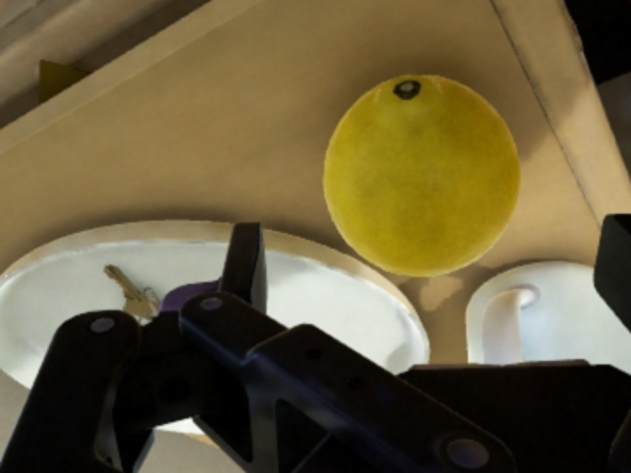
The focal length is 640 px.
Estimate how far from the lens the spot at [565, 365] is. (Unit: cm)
10.4 cm

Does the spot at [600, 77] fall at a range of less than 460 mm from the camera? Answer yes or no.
No

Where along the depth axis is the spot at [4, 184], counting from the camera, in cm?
28.5 cm

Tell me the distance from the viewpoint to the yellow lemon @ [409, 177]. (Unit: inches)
7.6 in

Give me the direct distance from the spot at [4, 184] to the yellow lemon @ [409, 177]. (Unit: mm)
191 mm

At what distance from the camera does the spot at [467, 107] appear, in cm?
19.9 cm

